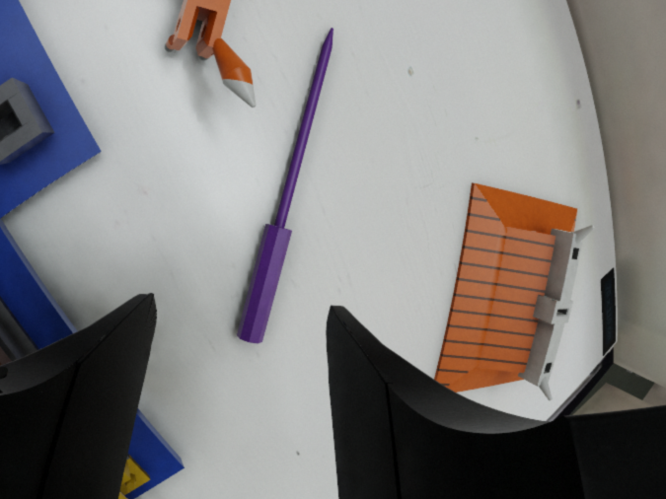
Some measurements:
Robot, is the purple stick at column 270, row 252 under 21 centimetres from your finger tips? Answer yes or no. Yes.
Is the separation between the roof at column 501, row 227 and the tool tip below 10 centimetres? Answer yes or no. No.
